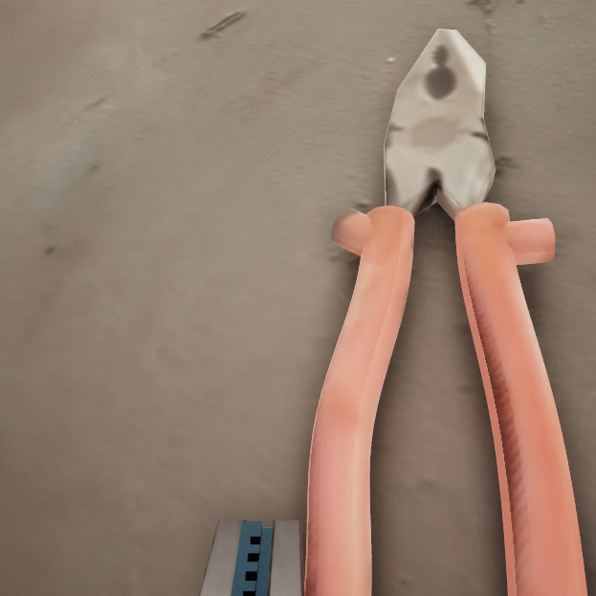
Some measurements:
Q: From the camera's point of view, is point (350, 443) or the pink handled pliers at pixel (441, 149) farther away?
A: the pink handled pliers at pixel (441, 149)
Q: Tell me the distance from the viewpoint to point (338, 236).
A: around 138 mm
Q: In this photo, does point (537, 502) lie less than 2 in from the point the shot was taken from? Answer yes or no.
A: no
